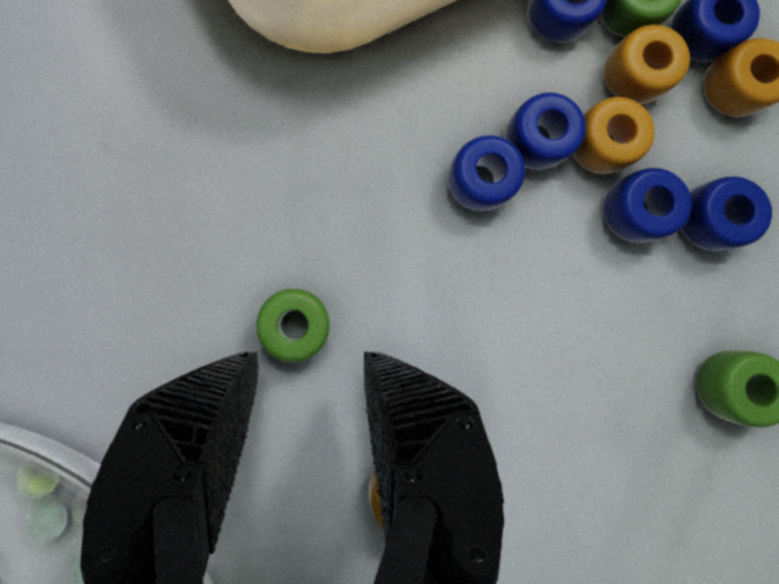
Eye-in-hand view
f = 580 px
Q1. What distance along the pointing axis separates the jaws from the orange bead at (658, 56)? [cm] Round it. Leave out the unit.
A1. 7

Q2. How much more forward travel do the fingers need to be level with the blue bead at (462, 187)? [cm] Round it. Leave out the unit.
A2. 4

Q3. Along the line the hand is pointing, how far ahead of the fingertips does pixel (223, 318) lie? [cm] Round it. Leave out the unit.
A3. 3

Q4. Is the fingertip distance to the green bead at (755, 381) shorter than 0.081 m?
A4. No

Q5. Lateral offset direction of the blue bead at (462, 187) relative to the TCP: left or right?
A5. right

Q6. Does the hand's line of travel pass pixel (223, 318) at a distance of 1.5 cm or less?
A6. No

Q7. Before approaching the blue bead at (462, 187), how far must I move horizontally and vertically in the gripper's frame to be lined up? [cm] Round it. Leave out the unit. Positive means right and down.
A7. 6, -5

